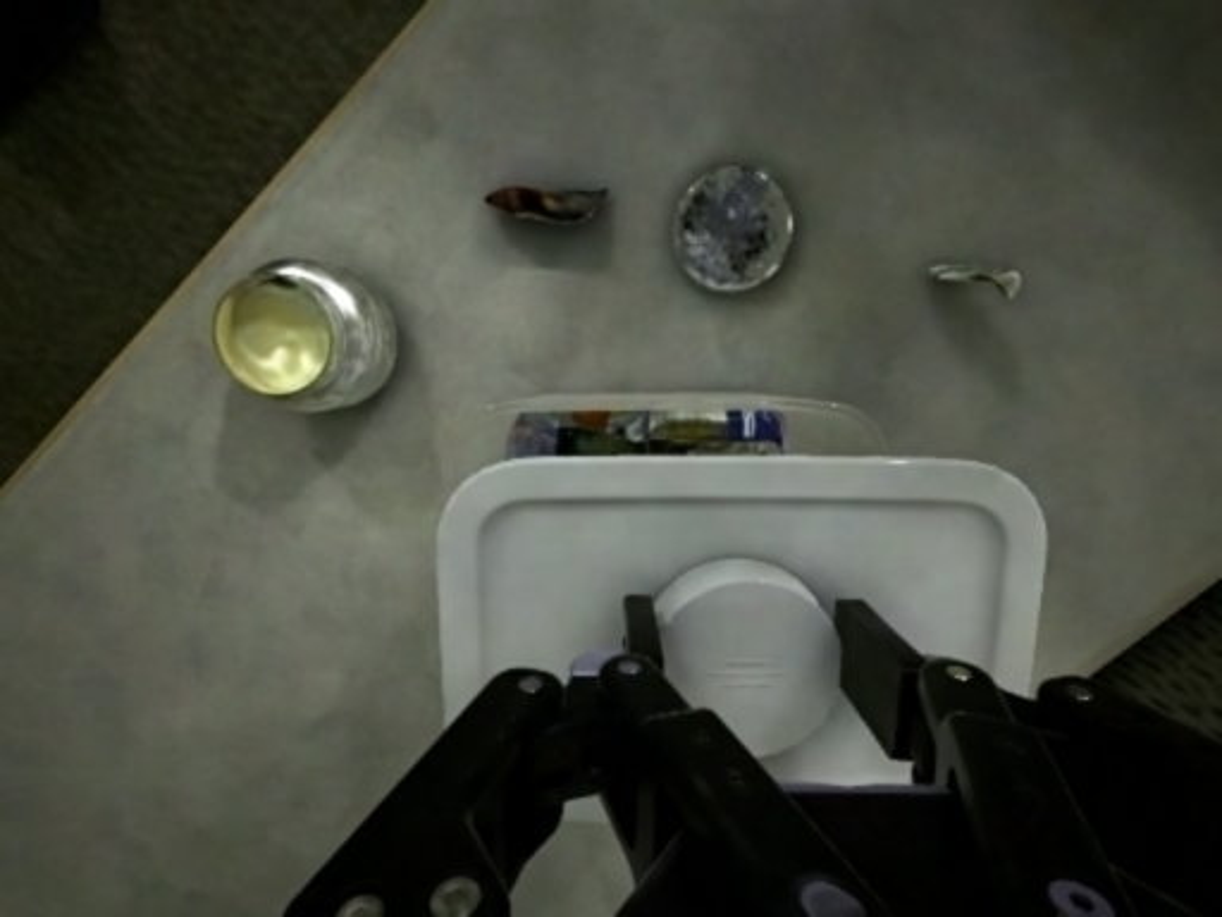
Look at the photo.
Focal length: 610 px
3D distance between the round silver lid seen at x=745, y=208 and the candle jar seen at x=301, y=309 ... 24 cm
the round silver lid seen at x=745, y=208 width, estimated ... 6 cm
